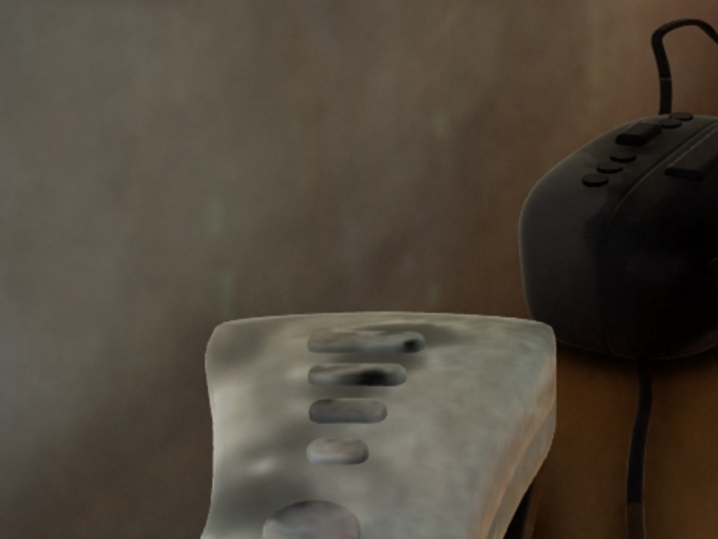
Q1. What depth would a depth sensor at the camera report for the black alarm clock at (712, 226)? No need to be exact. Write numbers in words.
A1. thirty-two centimetres

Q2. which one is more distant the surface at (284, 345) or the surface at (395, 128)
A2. the surface at (395, 128)

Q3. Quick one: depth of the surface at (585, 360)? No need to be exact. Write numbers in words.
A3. thirty-three centimetres

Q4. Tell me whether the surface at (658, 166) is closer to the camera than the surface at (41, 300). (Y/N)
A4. N

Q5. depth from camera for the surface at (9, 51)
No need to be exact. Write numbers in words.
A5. twenty-three centimetres

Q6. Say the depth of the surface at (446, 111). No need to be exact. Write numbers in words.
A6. forty centimetres

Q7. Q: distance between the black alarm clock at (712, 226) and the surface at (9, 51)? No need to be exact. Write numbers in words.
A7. eighteen centimetres

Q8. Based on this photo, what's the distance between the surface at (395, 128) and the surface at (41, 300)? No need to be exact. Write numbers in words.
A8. fifteen centimetres

